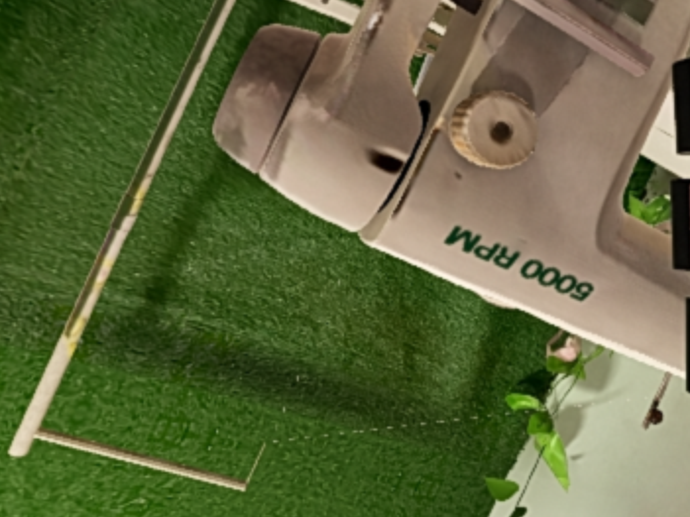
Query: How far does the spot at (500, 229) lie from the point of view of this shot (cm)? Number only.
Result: 29.5
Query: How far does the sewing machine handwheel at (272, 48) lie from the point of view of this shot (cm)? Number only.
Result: 27.5
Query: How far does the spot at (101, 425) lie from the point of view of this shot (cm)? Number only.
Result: 80.2
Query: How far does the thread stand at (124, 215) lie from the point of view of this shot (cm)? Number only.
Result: 59.4
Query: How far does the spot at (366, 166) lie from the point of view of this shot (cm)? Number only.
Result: 27.4
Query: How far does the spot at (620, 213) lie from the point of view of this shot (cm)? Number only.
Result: 32.0
